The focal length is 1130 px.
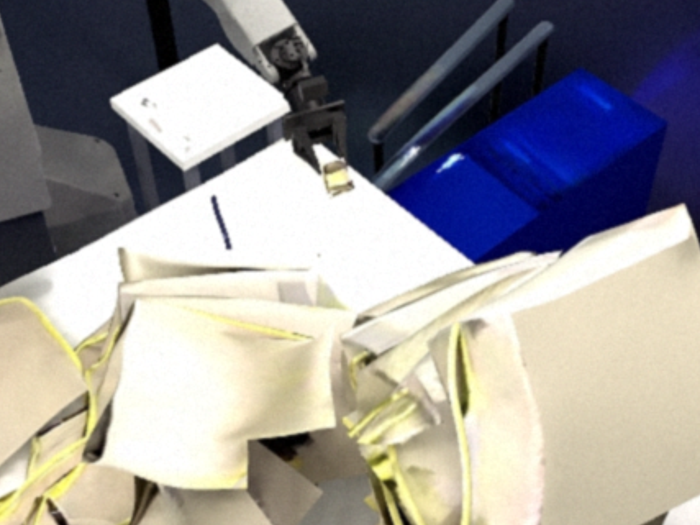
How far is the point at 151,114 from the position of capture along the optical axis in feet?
7.909

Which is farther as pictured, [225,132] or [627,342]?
[225,132]

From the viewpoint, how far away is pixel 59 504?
130.7 centimetres

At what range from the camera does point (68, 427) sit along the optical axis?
1.522 meters

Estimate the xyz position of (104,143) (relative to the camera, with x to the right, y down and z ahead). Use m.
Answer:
(-0.540, -0.261, 2.507)

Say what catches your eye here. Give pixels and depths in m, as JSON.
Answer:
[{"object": "white stool", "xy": [200, 95], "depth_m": 2.447}, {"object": "small block", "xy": [335, 186], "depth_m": 1.787}]

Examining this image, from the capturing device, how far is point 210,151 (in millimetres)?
2349

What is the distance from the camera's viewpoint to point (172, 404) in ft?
4.082

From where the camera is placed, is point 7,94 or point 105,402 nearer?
point 105,402

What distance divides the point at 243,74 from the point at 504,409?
1553 millimetres

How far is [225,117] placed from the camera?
2.400 meters

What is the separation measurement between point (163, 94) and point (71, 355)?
0.984 m

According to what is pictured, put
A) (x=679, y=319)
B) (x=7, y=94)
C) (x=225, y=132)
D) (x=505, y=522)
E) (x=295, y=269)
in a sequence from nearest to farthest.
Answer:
(x=505, y=522) → (x=679, y=319) → (x=295, y=269) → (x=7, y=94) → (x=225, y=132)

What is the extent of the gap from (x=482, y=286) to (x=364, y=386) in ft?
0.724

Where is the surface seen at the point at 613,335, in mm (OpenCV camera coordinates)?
(267, 74, 1127)

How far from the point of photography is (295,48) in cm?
186.4

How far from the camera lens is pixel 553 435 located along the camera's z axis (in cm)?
106.6

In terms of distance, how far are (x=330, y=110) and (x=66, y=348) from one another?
0.563 m
